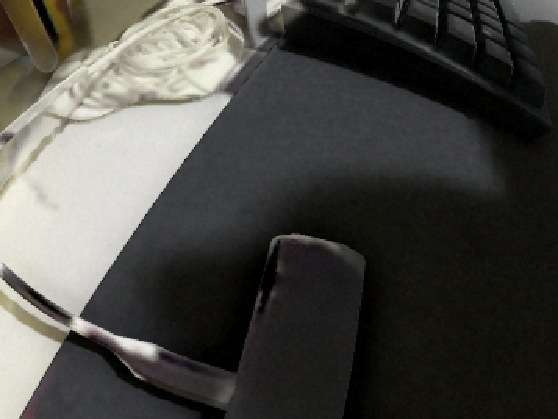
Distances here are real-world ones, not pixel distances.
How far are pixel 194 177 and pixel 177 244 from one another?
0.03 m

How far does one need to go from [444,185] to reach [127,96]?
0.406ft

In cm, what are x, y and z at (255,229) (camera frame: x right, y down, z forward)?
(-0.7, 0.6, 10.7)

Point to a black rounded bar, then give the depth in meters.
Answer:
(274, 386), 0.072 meters

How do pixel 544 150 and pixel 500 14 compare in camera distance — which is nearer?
pixel 544 150

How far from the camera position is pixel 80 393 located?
74mm

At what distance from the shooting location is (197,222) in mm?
106

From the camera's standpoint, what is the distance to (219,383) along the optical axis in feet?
0.24

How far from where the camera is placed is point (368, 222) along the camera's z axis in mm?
112

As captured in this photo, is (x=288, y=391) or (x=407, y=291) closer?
(x=288, y=391)

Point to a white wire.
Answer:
(183, 13)

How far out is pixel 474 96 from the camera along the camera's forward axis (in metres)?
0.15

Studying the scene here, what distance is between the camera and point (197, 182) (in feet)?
0.38

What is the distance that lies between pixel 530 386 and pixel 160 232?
11.9cm

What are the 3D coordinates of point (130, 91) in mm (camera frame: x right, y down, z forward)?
(-58, -48, 137)

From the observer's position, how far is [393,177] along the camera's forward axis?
12.5 centimetres

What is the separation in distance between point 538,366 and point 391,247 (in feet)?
0.20

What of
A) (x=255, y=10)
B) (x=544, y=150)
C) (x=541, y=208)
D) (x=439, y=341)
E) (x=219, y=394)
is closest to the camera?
(x=219, y=394)

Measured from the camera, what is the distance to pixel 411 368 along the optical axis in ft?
0.29
